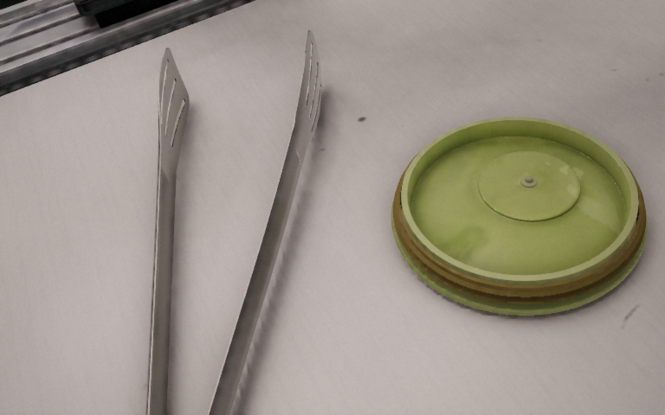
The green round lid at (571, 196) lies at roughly 30.0 cm from the camera.
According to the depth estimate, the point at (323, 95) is 39.9 cm from the camera.
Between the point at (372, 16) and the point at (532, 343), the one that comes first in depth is the point at (532, 343).
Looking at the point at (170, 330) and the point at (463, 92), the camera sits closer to the point at (170, 330).
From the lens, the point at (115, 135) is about 40.3 cm away.
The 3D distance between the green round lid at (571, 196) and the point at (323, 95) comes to 16.4 cm.
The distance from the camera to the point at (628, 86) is 36.2 cm.
